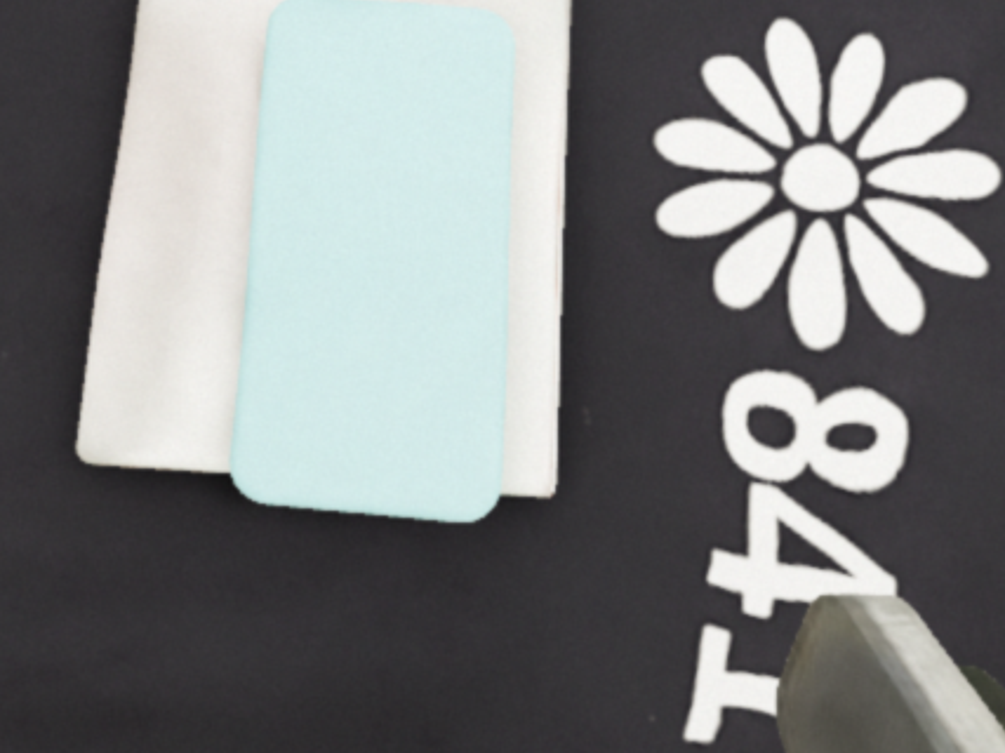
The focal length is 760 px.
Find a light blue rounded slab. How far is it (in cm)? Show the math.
Position in the image: (396, 140)
Edges: (361, 512), (405, 2)
Apparent span = sqrt((405 - 361)^2 + (512 - 2)^2) = 512 px
Actual span: about 14.0 cm
Distance = focal length * actual span / apparent span = 760 * 14.0 / 512 = 20.8 cm
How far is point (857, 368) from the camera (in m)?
0.23
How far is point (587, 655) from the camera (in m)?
0.22
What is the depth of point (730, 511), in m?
0.23
